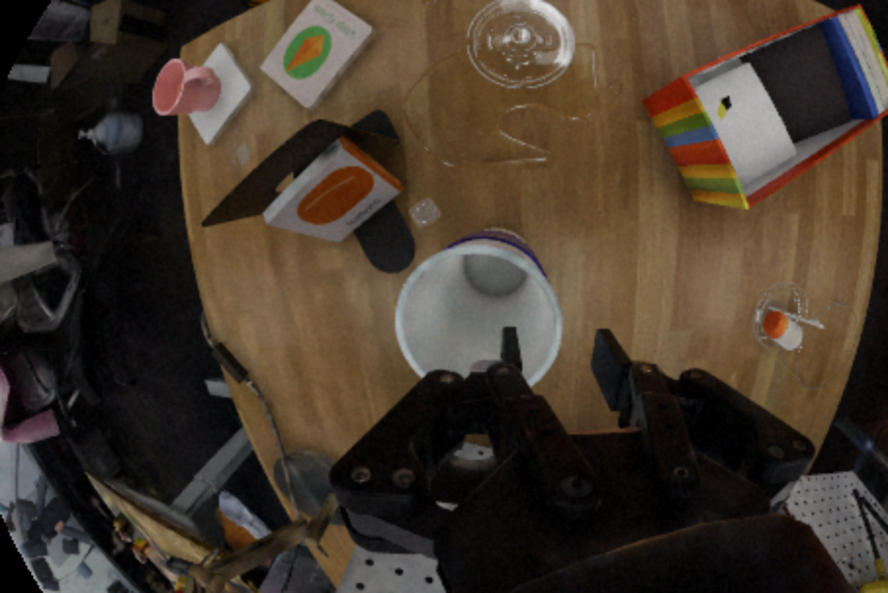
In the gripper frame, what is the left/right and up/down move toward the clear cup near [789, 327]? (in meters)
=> right 0.252 meters / down 0.037 meters
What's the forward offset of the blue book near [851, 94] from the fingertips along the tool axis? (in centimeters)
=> ~8.6 centimeters
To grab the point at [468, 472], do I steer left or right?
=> left
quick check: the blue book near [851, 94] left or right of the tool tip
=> right
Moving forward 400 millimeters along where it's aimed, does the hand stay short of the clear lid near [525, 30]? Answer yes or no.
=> no
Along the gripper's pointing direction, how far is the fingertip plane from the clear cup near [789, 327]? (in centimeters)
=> ~9.0 centimeters
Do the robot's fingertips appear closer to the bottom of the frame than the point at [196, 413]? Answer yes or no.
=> no
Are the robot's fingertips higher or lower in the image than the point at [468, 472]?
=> higher
